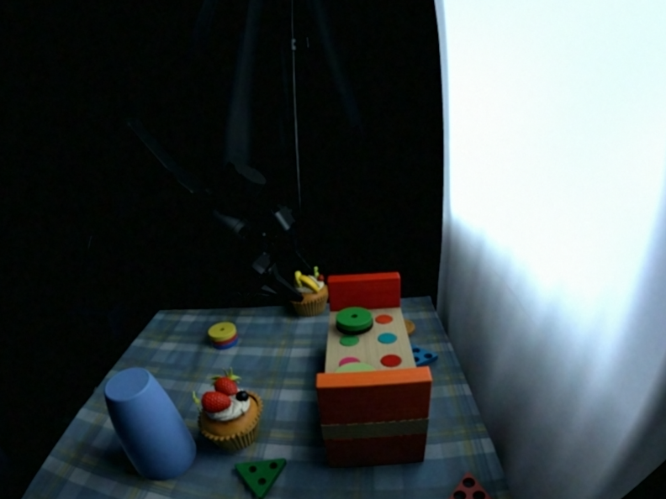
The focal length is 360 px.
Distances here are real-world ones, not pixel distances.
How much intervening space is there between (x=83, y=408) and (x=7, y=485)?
8.34 inches

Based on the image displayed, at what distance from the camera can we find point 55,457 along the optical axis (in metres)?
0.295

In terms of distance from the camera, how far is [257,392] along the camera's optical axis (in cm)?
42.2

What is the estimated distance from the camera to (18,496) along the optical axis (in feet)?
1.016

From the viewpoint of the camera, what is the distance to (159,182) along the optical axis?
562mm

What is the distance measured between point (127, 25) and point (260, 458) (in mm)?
1036

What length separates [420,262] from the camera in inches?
35.58

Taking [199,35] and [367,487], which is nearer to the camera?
[367,487]

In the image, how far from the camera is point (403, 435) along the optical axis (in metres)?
0.288

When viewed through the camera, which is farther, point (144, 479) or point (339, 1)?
point (339, 1)

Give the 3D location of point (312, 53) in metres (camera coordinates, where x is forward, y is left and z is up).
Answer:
(0.744, 0.050, 0.449)

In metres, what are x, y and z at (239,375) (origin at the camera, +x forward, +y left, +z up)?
(0.457, 0.128, -0.168)

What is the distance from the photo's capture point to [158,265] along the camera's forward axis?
3.609ft

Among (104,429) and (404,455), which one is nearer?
(404,455)

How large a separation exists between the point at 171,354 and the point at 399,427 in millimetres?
383

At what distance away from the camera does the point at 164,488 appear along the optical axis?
0.279m

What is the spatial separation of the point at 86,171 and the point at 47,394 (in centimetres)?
161.2
